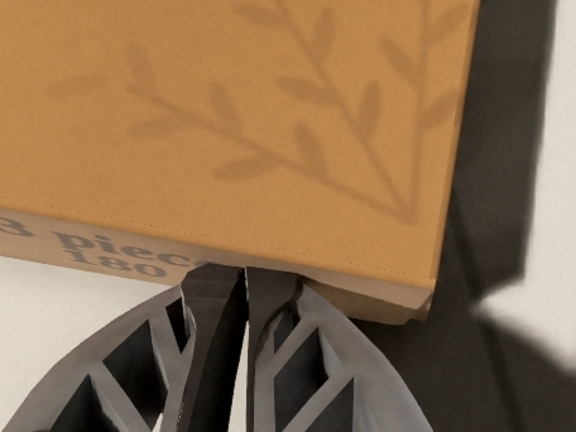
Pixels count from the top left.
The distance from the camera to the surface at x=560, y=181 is 0.18 meters.
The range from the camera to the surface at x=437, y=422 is 0.16 meters.
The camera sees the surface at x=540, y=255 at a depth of 0.17 meters.
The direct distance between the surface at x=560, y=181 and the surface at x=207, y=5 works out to 0.09 meters.
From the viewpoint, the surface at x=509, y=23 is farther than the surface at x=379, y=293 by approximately 0.05 meters.
